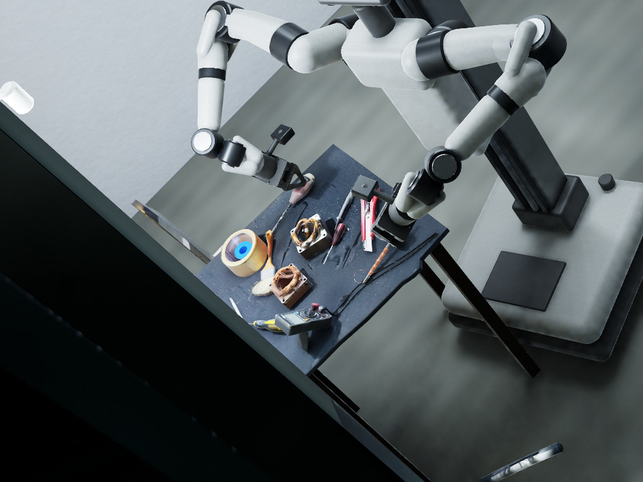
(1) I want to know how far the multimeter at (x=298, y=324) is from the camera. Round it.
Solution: It's about 2.5 metres away.
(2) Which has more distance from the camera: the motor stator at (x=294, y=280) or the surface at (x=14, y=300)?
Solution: Looks like the motor stator at (x=294, y=280).
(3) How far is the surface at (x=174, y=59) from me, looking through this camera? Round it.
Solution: 4.1 metres or so.
